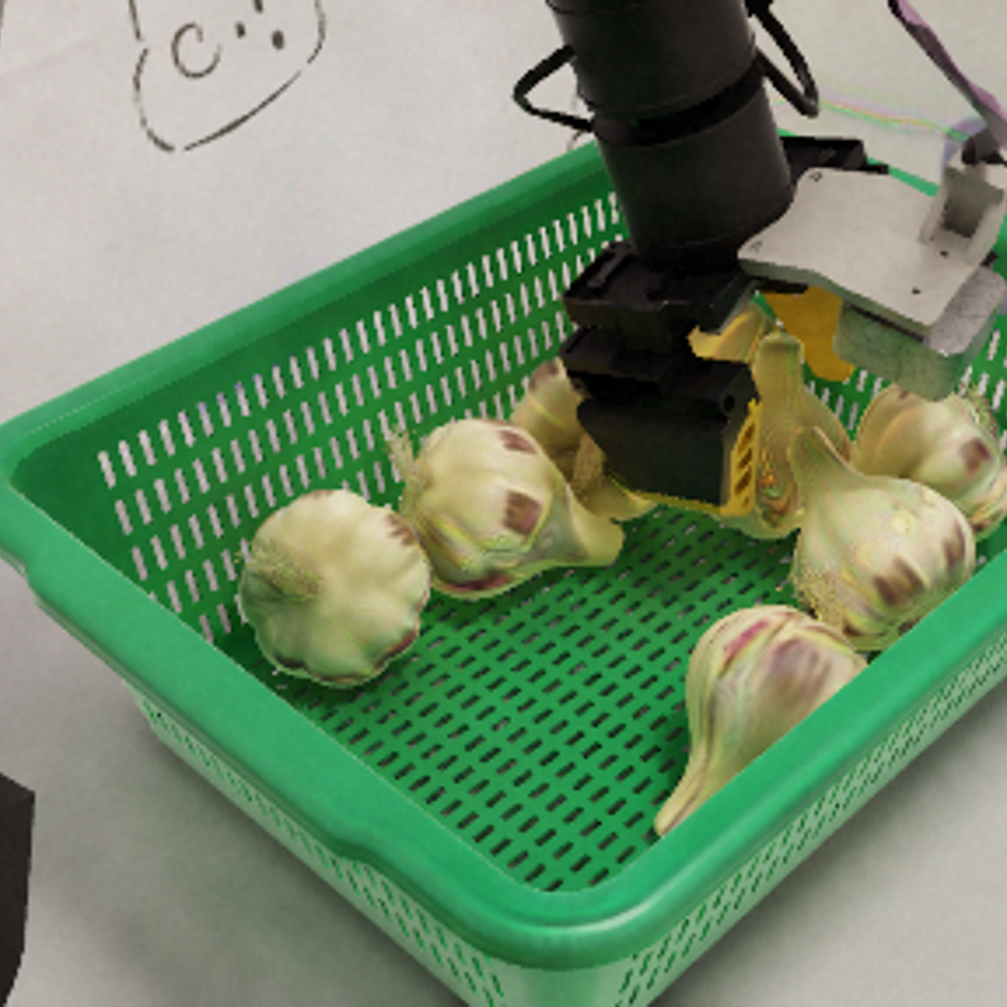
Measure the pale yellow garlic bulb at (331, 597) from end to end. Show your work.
Physical span ≈ 6.1 cm
Edge pixels: (309, 678), (359, 496)
Apparent span = √((359 − 309)² + (678 − 496)²) = 189 px
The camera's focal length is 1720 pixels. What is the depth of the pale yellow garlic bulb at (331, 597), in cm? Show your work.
Distance from the camera = focal length × physical span / apparent span = 1720 × 6.1 / 189 = 55.5 cm
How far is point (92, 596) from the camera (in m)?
0.458
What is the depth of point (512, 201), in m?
0.632
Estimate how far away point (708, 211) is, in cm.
54.2
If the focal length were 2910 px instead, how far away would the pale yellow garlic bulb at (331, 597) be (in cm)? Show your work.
Distance from the camera = focal length × physical span / apparent span = 2910 × 6.1 / 189 = 93.9 cm
